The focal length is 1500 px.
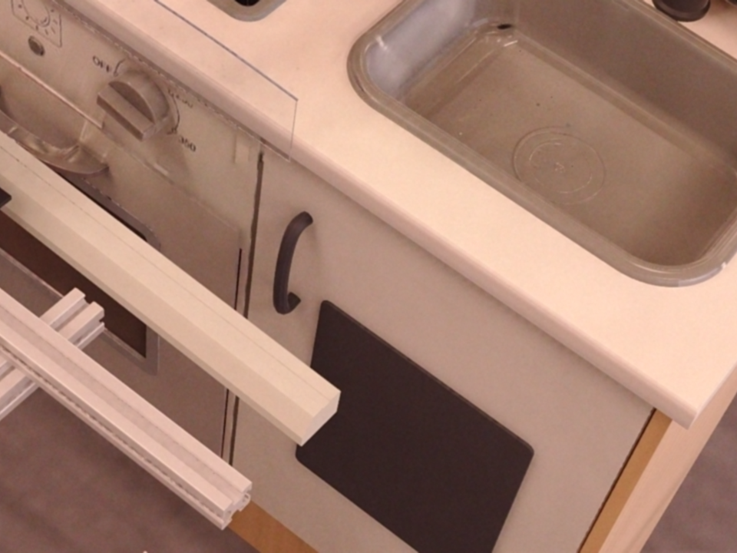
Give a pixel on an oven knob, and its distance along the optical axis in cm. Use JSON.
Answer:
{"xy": [149, 101], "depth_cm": 88.4}

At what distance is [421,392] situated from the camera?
35.91 inches

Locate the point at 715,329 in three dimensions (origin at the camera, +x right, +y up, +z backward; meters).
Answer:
(0.180, -0.028, -0.777)

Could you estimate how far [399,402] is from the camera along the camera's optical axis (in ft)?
3.07

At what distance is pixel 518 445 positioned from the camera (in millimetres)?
879

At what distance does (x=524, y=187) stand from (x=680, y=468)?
40.2 cm

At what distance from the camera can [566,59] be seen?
96.1cm

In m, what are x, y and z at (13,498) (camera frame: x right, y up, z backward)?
(-0.322, -0.201, -1.372)

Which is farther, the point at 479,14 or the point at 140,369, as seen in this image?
the point at 140,369

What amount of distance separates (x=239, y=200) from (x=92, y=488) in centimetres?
56.0

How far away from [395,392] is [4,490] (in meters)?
0.58

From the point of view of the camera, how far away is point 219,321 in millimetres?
740

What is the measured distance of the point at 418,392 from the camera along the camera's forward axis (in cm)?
91.4

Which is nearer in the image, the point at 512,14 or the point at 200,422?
the point at 512,14

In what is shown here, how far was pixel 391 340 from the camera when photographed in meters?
0.90

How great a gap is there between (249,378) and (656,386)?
0.20 metres

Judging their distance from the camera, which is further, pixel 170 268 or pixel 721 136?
pixel 721 136

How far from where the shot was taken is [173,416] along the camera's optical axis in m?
1.16
